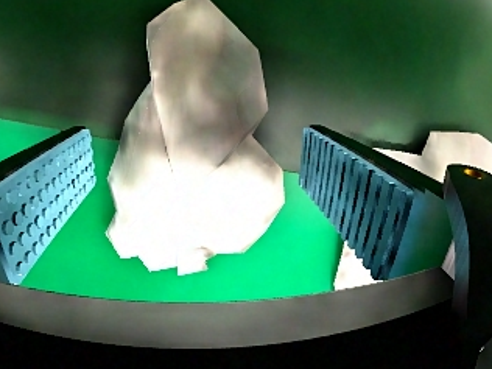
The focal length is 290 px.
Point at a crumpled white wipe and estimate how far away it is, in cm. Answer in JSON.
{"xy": [207, 77], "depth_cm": 9.6}
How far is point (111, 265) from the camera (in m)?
0.147
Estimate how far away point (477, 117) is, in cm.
13.2
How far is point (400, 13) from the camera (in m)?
0.116
